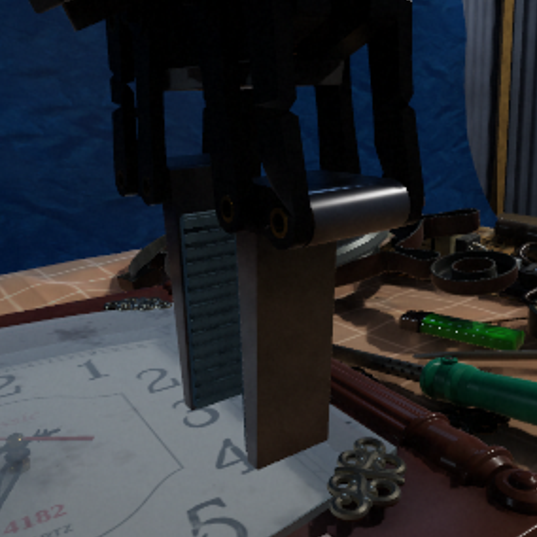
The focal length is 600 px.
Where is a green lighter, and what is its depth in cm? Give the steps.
Pixel: (477, 329)
Opposite edges: (399, 317), (523, 342)
Apparent size = √((523 - 399)² + (342 - 317)²) = 126 px
Real size ≈ 8.2 cm
Distance from the camera = focal length × real size / apparent size = 600 × 8.2 / 126 = 39.0 cm
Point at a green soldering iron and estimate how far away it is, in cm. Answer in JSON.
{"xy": [475, 392], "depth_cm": 30.2}
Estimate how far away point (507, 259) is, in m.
0.420
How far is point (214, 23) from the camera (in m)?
0.125
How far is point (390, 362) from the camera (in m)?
0.346
